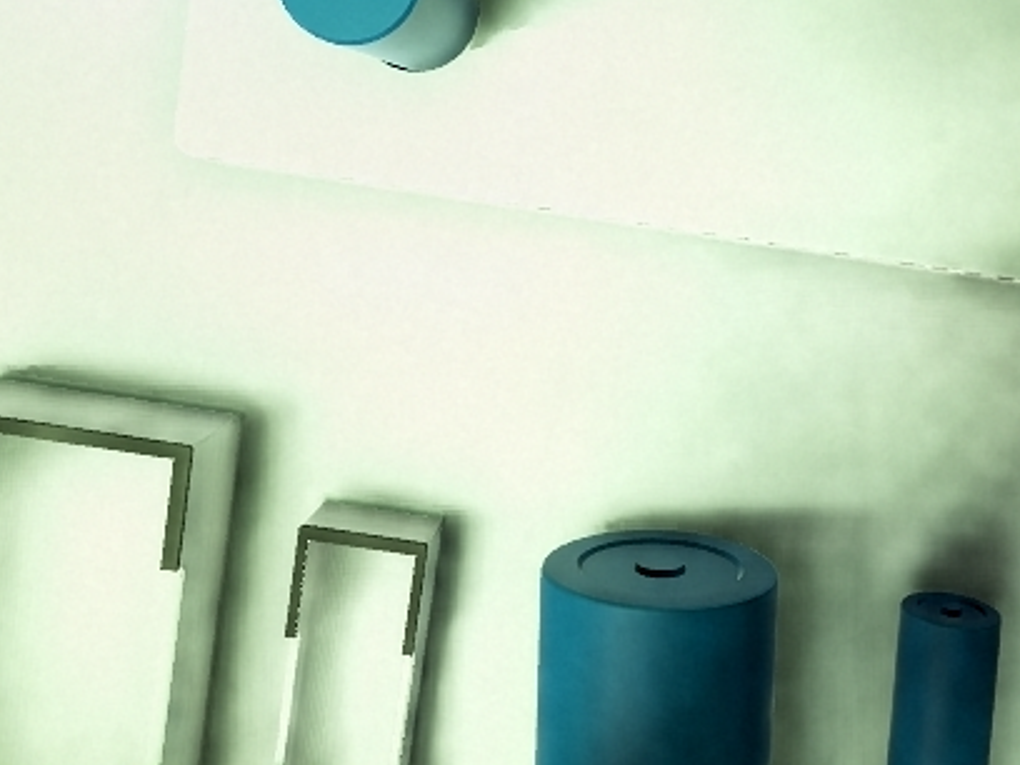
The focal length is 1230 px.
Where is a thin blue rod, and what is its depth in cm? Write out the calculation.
Location: (941, 631)
Endpoints: (892, 692), (994, 701)
Size in pixels = √((994 − 892)² + (701 − 692)²) = 102 px
True size ≈ 1.4 cm
Depth = focal length × true size / size in pixels = 1230 × 1.4 / 102 = 16.9 cm
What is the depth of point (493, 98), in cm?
16.8
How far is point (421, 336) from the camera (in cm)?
18.5
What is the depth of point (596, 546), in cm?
17.8
